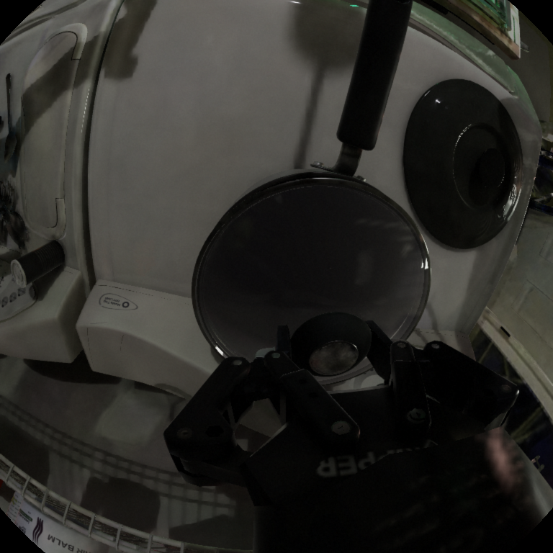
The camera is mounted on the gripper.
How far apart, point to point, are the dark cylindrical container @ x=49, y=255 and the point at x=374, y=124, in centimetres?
42.1 centimetres
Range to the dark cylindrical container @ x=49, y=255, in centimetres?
25.6 centimetres
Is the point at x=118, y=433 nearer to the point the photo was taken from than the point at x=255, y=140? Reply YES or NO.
NO
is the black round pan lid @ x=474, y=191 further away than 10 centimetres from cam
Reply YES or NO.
YES
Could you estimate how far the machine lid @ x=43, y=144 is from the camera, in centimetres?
20.5 centimetres
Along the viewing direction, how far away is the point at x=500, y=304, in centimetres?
111.4 centimetres
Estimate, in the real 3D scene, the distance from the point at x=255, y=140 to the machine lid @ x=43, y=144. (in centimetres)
31.4 centimetres
